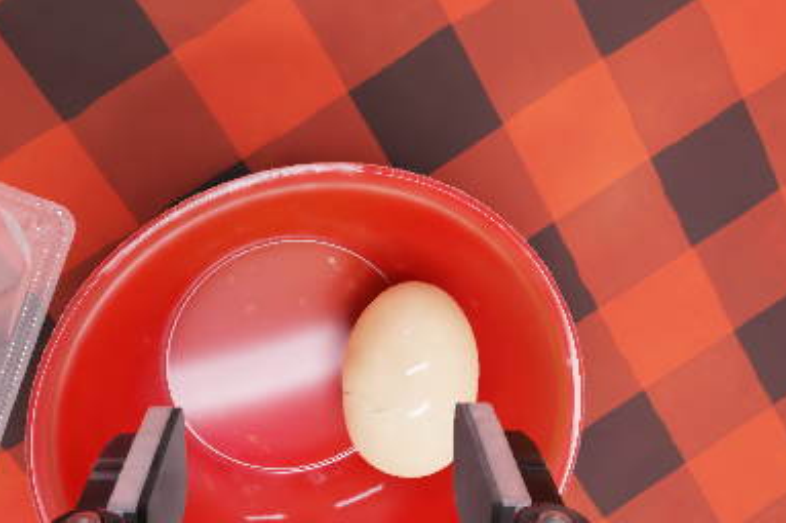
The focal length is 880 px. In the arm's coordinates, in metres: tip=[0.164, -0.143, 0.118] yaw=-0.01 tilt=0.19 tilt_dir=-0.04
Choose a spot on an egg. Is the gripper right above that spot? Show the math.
Egg: at (411, 353)
Where the gripper would land: (251, 256)
Gap right in the picture ≈ 0.044 m
Gap up in the picture ≈ -0.021 m
Picture right, in the arm's axes = (cos(yaw), sin(yaw)) = (cos(-0.01), sin(-0.01)) = (1.000, -0.010)
Picture up, in the arm's axes = (-sin(yaw), cos(yaw)) = (0.010, 1.000)
Move = gap right × picture right + gap up × picture up = 0.044 × (1.000, -0.010) + (-0.021) × (0.010, 1.000) = (0.044, -0.021) m
Target = tip + move = (0.164, -0.143) + (0.044, -0.021) = (0.208, -0.164) m
Distance to move = √(0.044² + (-0.021)²) = 0.049 m
Lined up (within 0.02 m)? 0.049 ≥ 0.02, so no
